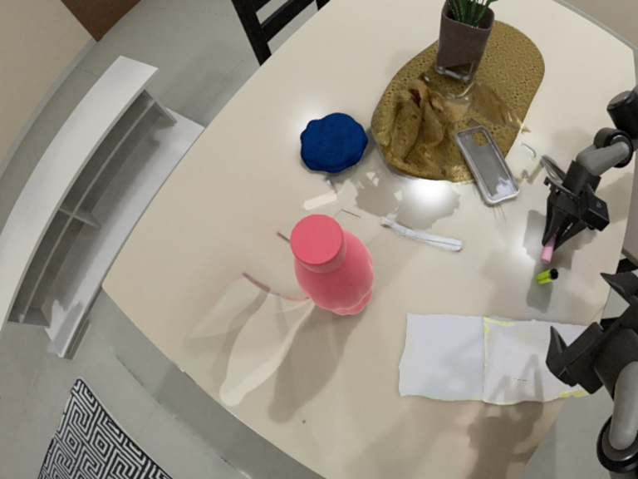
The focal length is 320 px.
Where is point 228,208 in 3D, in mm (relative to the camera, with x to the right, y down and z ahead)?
(-165, -56, 563)

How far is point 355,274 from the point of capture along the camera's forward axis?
252 millimetres

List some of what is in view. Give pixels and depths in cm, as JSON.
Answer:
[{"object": "blue cloth", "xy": [328, 152], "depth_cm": 52.9}, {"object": "narrow white strip", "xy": [451, 242], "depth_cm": 48.2}, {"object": "grey phone case", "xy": [479, 165], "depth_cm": 50.8}, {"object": "golden brown cloth", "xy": [409, 115], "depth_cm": 53.4}]

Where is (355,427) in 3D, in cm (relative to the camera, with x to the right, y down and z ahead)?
(5.5, 28.7, 43.0)

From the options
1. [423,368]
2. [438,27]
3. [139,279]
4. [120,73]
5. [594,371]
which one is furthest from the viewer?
[120,73]

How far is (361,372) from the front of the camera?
0.453 metres

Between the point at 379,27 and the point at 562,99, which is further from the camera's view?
the point at 379,27

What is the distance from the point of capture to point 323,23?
26.35 inches

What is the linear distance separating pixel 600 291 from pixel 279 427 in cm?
60.3

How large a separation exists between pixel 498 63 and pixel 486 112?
0.543 feet

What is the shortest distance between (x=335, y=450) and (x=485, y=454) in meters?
0.244

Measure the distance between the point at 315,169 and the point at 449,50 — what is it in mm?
351

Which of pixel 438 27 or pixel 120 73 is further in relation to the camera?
pixel 120 73

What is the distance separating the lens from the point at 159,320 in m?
0.526

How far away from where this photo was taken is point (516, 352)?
415mm

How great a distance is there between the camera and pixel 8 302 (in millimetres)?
892

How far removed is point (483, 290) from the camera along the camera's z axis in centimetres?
45.6

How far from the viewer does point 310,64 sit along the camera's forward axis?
63.2cm
